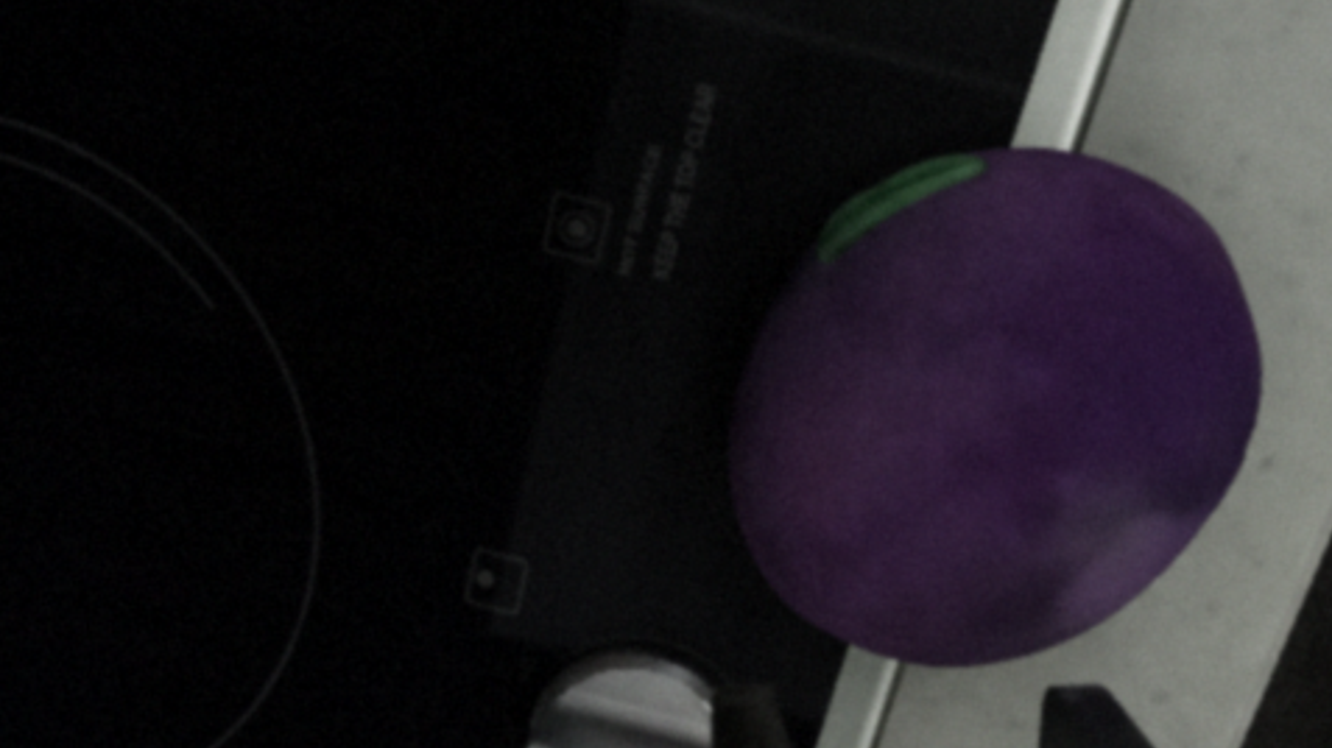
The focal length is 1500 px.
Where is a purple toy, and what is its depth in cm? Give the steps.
Location: (1073, 422)
Endpoints: (837, 638), (1146, 176)
Size in the image = sqrt((1146 - 837)**2 + (638 - 176)**2) = 556 px
True size ~ 8.0 cm
Depth = focal length * true size / size in the image = 1500 * 8.0 / 556 = 21.6 cm
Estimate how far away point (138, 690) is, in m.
0.30
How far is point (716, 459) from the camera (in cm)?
27.5
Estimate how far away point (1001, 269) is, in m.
0.20
